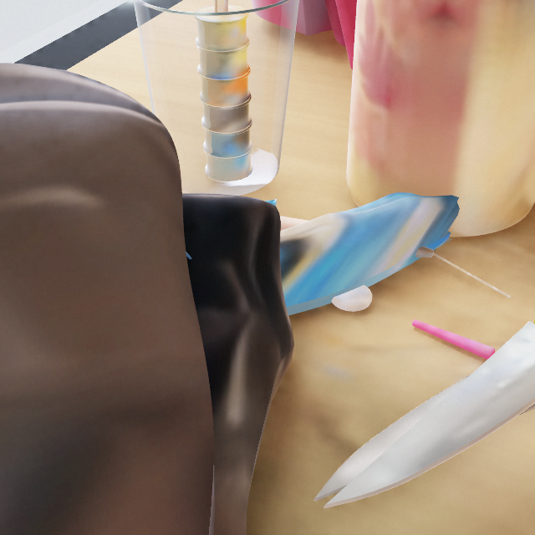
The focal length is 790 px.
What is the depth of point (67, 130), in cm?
19.4
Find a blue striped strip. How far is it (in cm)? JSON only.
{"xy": [354, 244], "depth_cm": 27.7}
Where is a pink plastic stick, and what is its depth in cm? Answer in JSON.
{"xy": [457, 341], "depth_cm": 25.8}
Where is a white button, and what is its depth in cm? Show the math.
Pixel: (352, 298)
Edge pixels: (338, 307), (371, 293)
Span in pixels = sqrt((371 - 338)^2 + (307 - 293)^2) = 36 px
True span: about 1.3 cm
Depth = focal length * true span / span in pixels = 790 * 1.3 / 36 = 28.5 cm
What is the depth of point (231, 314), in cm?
20.7
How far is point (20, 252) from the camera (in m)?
0.161
